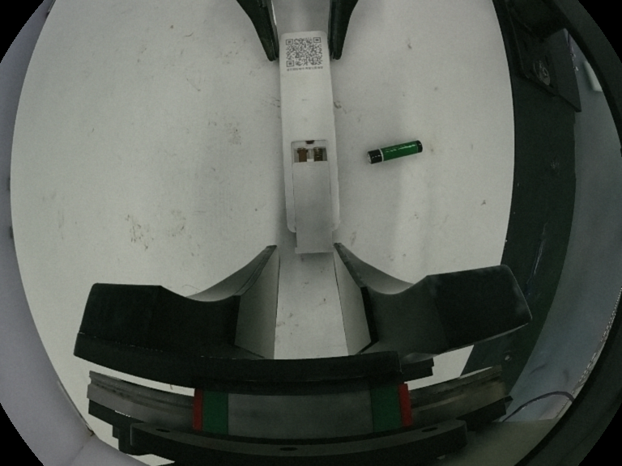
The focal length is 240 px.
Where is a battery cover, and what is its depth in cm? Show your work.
Pixel: (314, 209)
Opposite edges: (311, 158), (314, 252)
Size in the image = √((314 - 311)² + (252 - 158)²) = 94 px
Actual size ≈ 6.3 cm
Distance from the camera = focal length × actual size / size in the image = 240 × 6.3 / 94 = 16.1 cm
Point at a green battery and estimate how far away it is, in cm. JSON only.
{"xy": [372, 154], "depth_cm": 16.4}
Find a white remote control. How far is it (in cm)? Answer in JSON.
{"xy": [316, 110], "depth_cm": 14.8}
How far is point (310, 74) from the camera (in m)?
0.143
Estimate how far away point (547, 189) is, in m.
0.174
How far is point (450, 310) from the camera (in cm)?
3.2
